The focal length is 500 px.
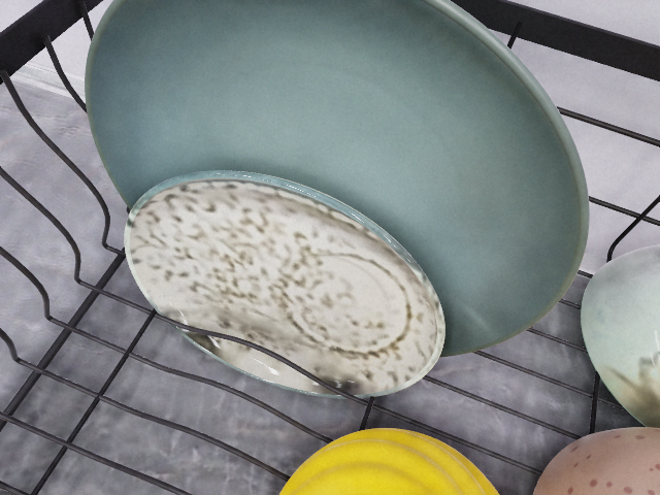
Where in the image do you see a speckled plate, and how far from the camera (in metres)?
(272, 283), 0.256 metres

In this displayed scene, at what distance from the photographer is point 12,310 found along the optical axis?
29.4 cm

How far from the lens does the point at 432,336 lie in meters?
0.235

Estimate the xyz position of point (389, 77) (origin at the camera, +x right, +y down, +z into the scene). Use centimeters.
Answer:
(2.1, -5.9, 17.5)

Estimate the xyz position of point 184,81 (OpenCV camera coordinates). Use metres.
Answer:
(-0.061, -0.069, 0.208)

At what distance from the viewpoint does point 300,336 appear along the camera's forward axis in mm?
273

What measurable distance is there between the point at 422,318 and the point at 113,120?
0.167 m

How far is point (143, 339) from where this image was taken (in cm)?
29.4

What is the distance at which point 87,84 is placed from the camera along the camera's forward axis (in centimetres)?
20.1

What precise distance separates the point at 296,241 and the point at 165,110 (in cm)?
8.3

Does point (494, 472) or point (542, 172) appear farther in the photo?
point (494, 472)

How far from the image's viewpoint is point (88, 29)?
0.769ft

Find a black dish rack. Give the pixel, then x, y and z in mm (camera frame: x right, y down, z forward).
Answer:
(31, 26), at (-124, -92, 207)

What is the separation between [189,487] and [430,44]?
0.239 meters

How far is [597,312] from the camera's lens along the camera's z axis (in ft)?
0.952

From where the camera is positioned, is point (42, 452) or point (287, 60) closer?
point (287, 60)

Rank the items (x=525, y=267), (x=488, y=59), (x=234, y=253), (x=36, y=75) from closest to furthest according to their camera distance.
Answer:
(x=488, y=59) → (x=525, y=267) → (x=234, y=253) → (x=36, y=75)

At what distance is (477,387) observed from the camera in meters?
0.302

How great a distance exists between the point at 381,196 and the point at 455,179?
0.035 metres
